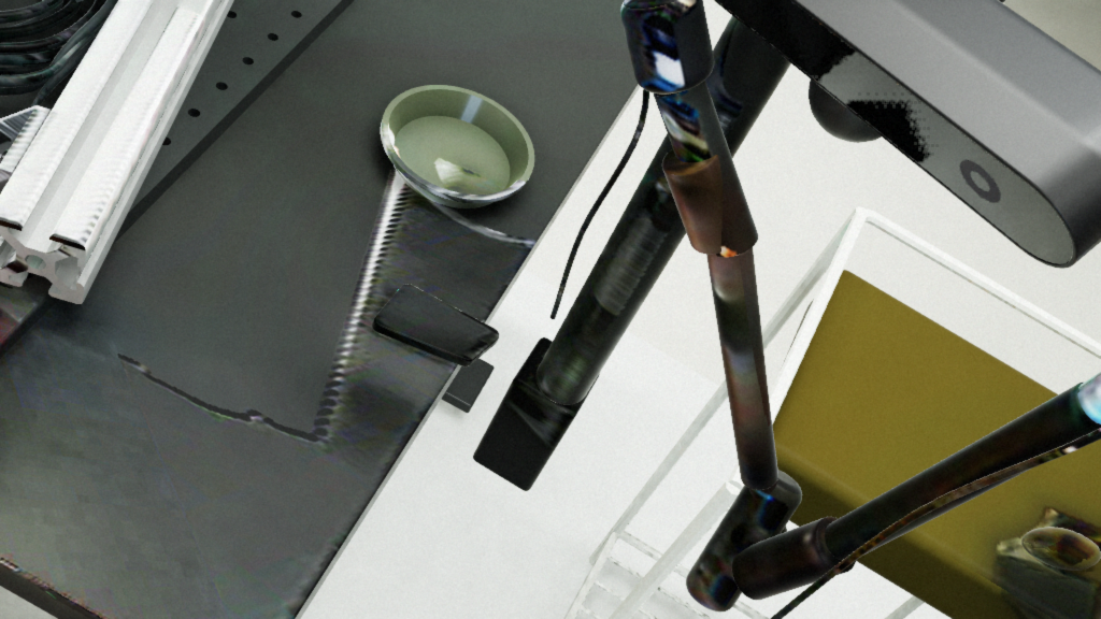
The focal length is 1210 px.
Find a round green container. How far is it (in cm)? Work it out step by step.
Pixel: (487, 163)
Edge pixels: (384, 111), (526, 182)
Size in pixels = sqrt((526 - 384)^2 + (182 - 111)^2) = 159 px
Actual size: about 8.2 cm
Distance from the camera = focal length * actual size / size in pixels = 1210 * 8.2 / 159 = 62.4 cm
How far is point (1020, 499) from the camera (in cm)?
85.7
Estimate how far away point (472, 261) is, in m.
0.61
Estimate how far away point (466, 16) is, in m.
0.72
